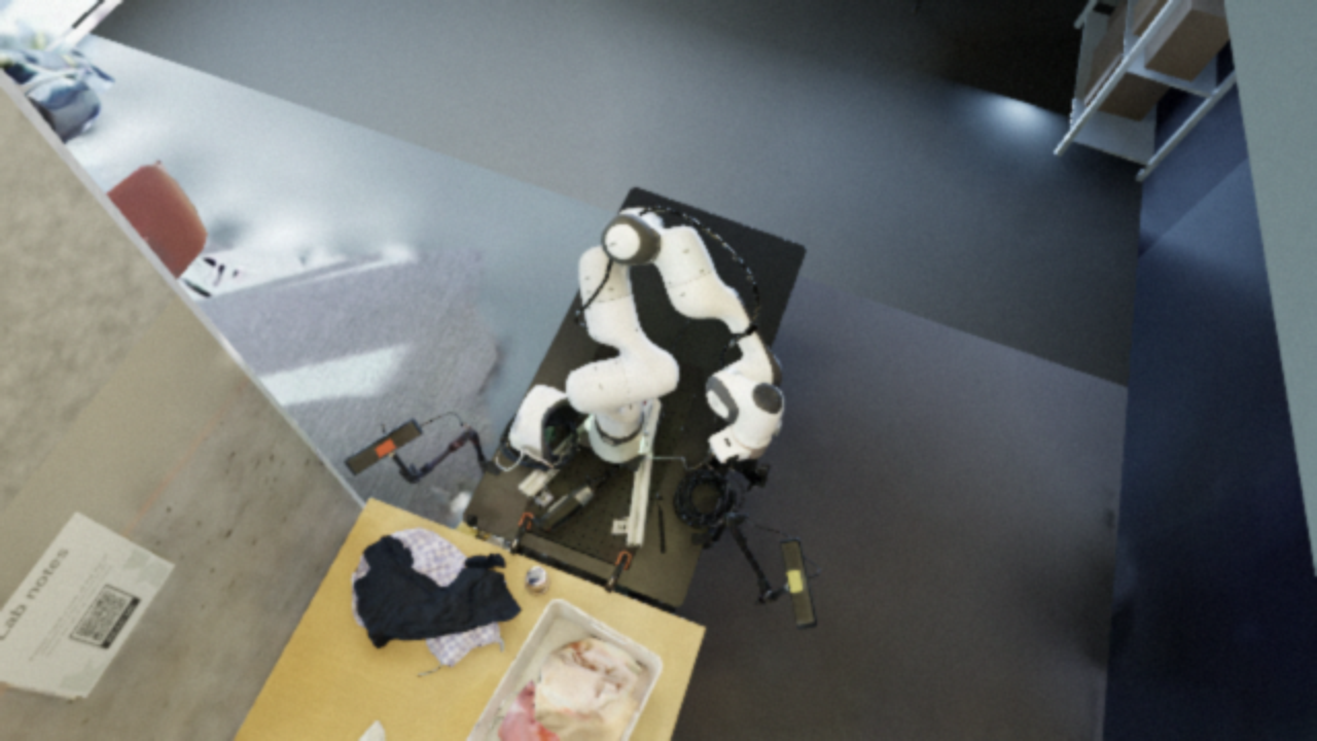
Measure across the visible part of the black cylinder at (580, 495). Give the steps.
Physical span ~ 26.6 cm
Opposite edges: (538, 528), (620, 465)
Span in the image = sqrt((620 - 538)**2 + (528 - 465)**2) = 103 px
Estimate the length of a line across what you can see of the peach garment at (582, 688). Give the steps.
Physical span ~ 21.4 cm
Opposite edges: (537, 683), (631, 695)
Span in the image = sqrt((631 - 537)**2 + (695 - 683)**2) = 95 px
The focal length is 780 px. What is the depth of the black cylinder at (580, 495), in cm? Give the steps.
Depth = focal length * physical span / span in the image = 780 * 26.6 / 103 = 201.4 cm
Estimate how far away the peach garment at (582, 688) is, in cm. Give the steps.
Depth = focal length * physical span / span in the image = 780 * 21.4 / 95 = 175.7 cm
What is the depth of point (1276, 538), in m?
2.163
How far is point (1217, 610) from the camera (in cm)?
229.1
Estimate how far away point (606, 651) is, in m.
1.817
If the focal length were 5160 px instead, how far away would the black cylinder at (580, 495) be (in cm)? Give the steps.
Depth = focal length * physical span / span in the image = 5160 * 26.6 / 103 = 1332.6 cm
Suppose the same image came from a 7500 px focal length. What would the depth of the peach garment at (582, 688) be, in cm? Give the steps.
Depth = focal length * physical span / span in the image = 7500 * 21.4 / 95 = 1689.5 cm
